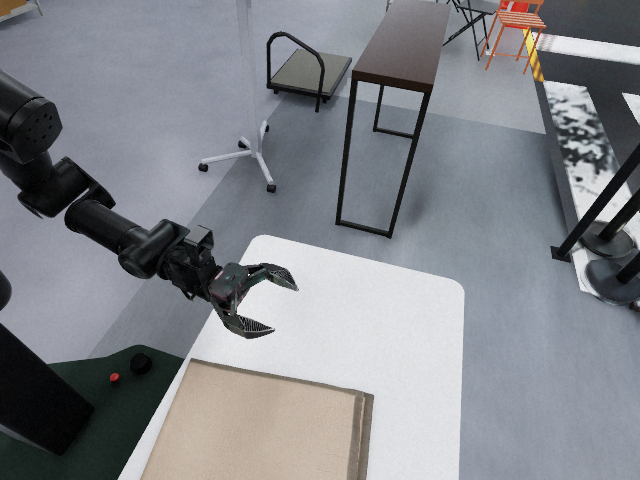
How far is the post at [595, 285] from the point at [229, 339]? A rough figure will do. Tell me briefly.
Just about 2.0 meters.
How far is the point at [142, 298] from the point at [498, 381]? A rough figure will do. Tell me briefly.
Just about 1.7 meters.
How far is the point at [291, 185] from the point at [68, 365]? A rough figure will do. Tell me briefly.
Just about 1.6 meters.
How far is the point at [44, 325] from the point at [585, 216]? A rough figure will do. Tell me briefly.
Just about 2.7 meters.
